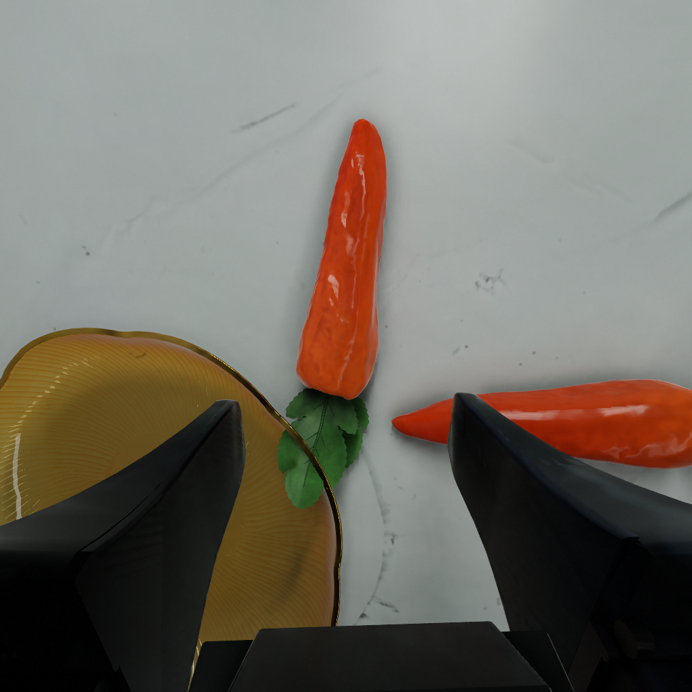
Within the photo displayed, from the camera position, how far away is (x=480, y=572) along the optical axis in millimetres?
225

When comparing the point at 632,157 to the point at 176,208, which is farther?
the point at 176,208

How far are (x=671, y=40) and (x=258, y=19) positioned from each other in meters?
0.20

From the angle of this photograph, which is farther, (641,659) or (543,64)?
(543,64)

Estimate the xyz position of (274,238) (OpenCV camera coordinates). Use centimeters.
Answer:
(-4.1, -6.2, 21.9)

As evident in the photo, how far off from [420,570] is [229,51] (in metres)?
0.32

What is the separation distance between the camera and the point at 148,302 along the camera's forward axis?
0.24 meters

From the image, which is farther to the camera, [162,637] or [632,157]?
[632,157]

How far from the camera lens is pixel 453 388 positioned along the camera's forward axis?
213 millimetres

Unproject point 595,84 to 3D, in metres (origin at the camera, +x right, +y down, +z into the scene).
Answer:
(0.117, -0.123, 0.180)

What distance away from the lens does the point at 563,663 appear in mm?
63

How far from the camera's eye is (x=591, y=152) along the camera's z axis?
0.18m

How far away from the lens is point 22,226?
24.9cm

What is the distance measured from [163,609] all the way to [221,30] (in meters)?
0.26

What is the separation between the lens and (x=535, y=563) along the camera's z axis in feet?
0.23

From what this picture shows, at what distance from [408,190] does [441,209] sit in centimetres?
2.0

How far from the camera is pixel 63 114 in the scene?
0.761ft
